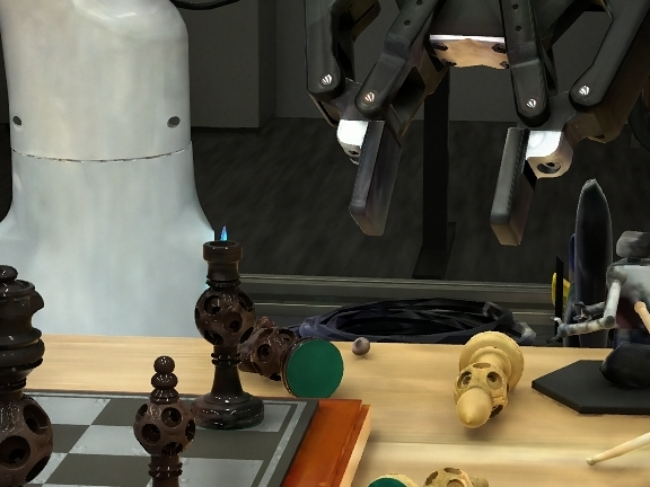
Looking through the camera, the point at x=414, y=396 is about 1.052 m away.
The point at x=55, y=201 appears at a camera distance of 1.324 m.
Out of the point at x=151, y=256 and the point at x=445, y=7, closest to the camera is the point at x=445, y=7.
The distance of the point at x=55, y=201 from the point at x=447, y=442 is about 0.420 m.
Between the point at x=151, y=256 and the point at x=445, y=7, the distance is 0.552 m.
